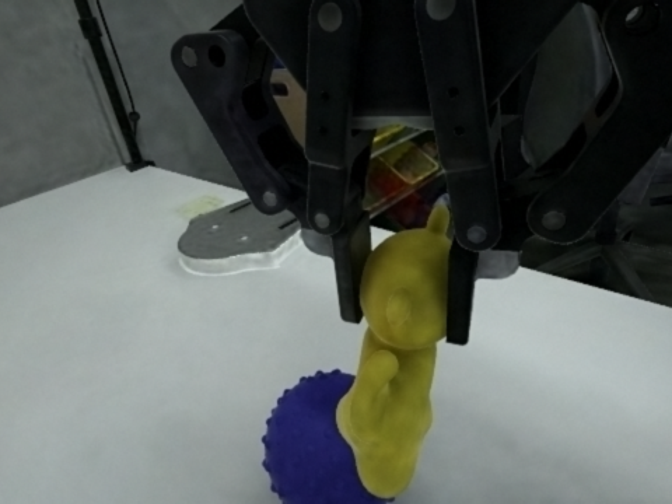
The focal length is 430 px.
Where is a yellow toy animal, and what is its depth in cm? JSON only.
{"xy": [394, 280], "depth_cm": 14.0}
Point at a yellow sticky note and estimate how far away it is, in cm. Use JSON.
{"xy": [203, 202], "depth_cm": 75.5}
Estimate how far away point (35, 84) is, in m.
0.899
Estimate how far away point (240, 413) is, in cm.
34.2
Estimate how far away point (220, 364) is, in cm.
39.4
